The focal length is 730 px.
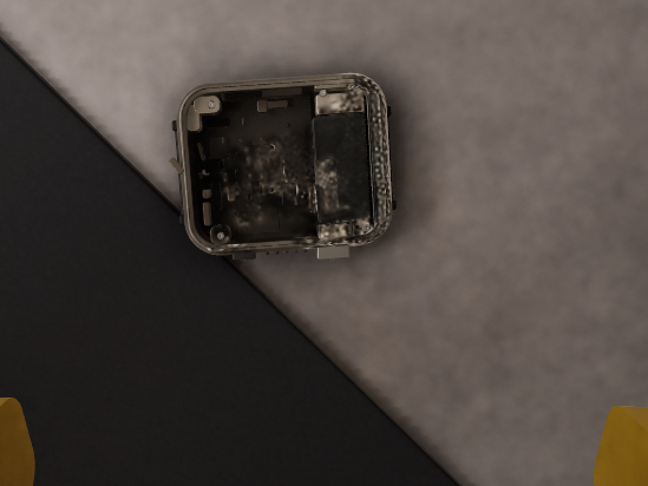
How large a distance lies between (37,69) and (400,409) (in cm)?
11.3

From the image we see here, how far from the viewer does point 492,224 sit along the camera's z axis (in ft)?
0.544

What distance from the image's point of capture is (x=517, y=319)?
0.168 metres

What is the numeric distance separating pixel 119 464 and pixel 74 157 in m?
0.071

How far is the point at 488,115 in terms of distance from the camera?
16.3 centimetres

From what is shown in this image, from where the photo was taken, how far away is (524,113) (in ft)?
0.536

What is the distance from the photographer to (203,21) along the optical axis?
0.524 feet

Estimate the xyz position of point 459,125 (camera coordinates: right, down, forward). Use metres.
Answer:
(0.030, -0.026, 0.163)

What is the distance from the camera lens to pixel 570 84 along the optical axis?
0.534 feet

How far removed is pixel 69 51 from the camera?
0.160m

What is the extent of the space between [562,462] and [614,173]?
2.65 inches

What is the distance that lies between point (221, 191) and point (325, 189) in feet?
0.074

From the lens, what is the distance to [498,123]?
0.163m

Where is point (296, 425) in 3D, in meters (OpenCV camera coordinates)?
(-0.006, 0.042, 0.167)
